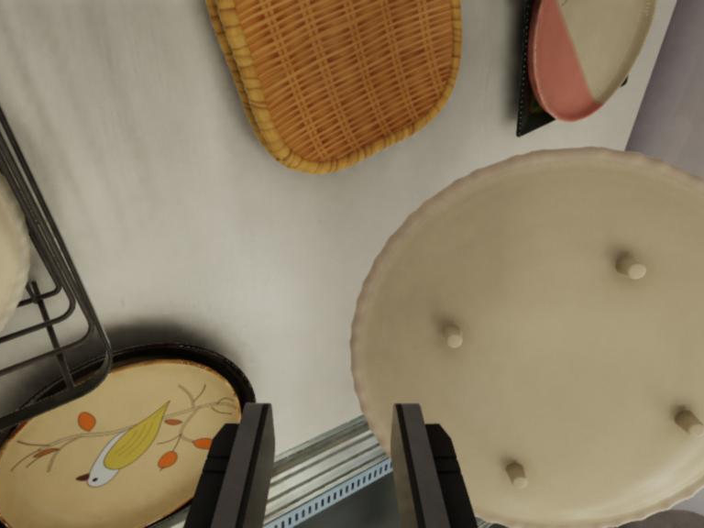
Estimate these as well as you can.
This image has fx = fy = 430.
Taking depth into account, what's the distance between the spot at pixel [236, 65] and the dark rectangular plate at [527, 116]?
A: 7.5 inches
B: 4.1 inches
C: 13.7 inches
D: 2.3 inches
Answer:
C: 13.7 inches
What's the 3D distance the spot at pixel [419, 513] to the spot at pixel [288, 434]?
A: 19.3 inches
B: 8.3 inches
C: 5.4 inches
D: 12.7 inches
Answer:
A: 19.3 inches
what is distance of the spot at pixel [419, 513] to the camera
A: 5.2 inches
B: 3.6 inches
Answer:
B: 3.6 inches
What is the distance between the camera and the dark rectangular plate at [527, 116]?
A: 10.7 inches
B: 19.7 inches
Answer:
B: 19.7 inches
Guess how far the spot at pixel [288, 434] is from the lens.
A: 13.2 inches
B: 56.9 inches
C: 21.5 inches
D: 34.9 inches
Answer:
C: 21.5 inches
